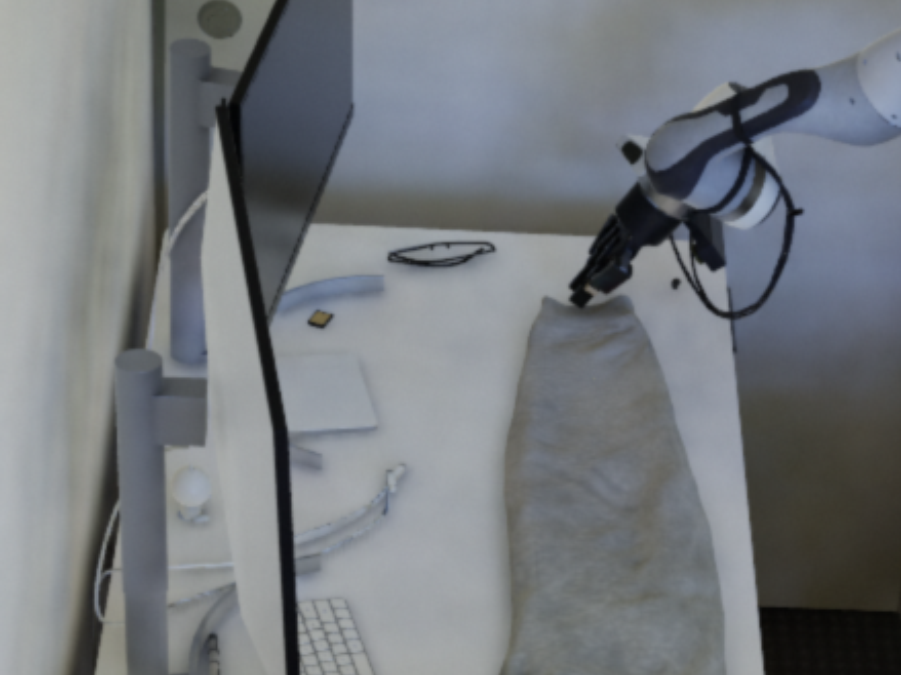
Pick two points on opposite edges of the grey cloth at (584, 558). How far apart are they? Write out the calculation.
Actual span ~ 23.9 cm
Endpoints: (511, 573), (711, 535)
Apparent span = sqrt((711 - 511)**2 + (573 - 535)**2) = 204 px
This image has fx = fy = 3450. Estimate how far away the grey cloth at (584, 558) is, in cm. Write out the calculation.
Depth = focal length * actual span / apparent span = 3450 * 23.9 / 204 = 404.2 cm
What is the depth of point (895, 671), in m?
5.059
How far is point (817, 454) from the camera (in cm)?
499.4
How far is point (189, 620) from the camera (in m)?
3.806
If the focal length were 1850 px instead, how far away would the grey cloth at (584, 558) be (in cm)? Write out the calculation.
Depth = focal length * actual span / apparent span = 1850 * 23.9 / 204 = 216.7 cm
